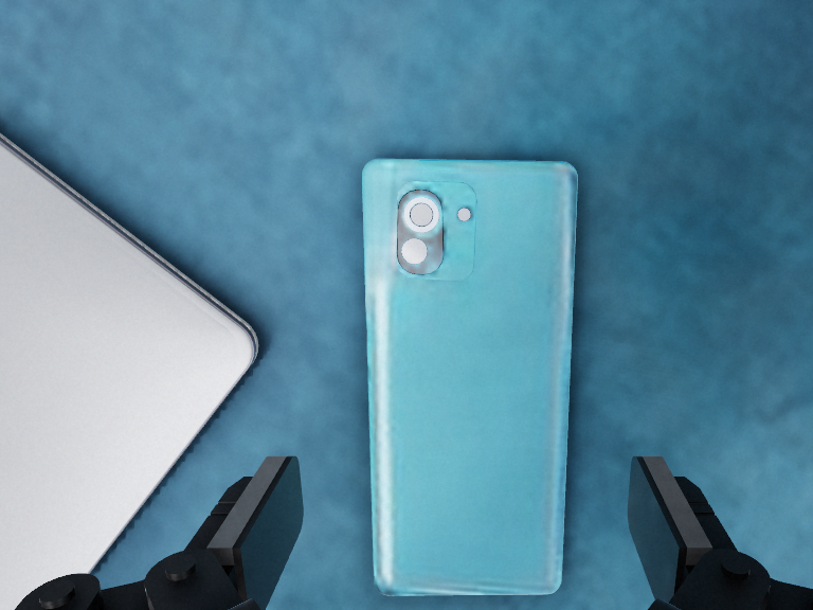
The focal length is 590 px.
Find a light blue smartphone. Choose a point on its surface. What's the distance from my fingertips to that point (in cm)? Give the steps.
Where the fingertips would meet: pixel (465, 474), depth: about 16.0 cm
Light blue smartphone: pixel (465, 229), depth: about 20.6 cm
Ahead = object depth - fingertip depth = 20.6 - 16.0 = 4.6 cm
Right of the fingertips: about -0.1 cm
Down from the fingertips: about -7.2 cm
Total distance = sqrt(ahead^2 + right^2 + down^2) = sqrt(4.6^2 + (-0.1)^2 + (-7.2)^2) = 8.5 cm
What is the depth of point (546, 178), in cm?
20.5
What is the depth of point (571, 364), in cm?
22.3
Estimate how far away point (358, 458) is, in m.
0.228
